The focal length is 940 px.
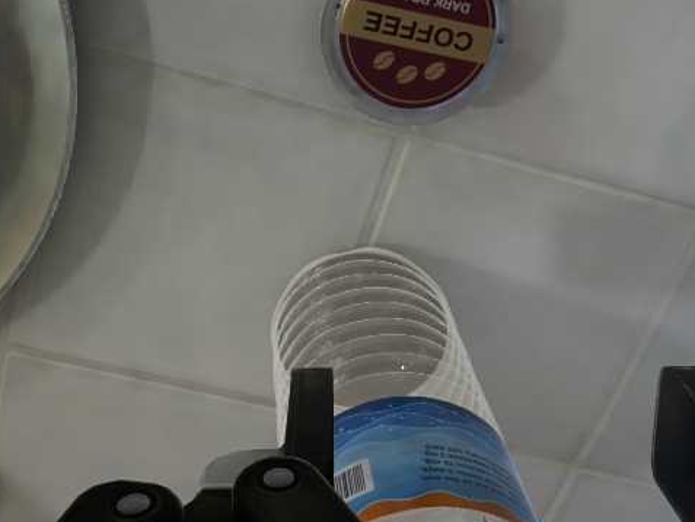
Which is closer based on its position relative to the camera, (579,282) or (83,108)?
(83,108)

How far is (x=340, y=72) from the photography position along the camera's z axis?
0.247 meters

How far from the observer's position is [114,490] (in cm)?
11.7

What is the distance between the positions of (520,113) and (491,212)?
3.5 cm

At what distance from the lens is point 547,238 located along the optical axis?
0.328 m

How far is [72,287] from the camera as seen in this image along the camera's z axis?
31.7cm

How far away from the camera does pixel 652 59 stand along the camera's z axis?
304mm

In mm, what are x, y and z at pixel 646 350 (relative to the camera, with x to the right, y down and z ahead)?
(110, 33, 353)

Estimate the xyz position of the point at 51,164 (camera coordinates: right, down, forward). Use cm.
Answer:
(-8.6, -2.8, 26.8)

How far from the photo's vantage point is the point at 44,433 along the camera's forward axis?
13.46 inches

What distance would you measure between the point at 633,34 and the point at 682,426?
0.582 feet

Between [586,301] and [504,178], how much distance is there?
5.9cm

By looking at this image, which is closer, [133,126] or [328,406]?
[328,406]

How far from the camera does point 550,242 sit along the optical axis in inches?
12.94

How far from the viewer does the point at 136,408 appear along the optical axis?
341 mm

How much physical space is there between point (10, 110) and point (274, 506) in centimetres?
20.0

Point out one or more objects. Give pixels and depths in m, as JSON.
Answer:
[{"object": "small sealed cup", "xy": [408, 19], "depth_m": 0.242}]

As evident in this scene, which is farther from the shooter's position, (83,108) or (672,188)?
(672,188)
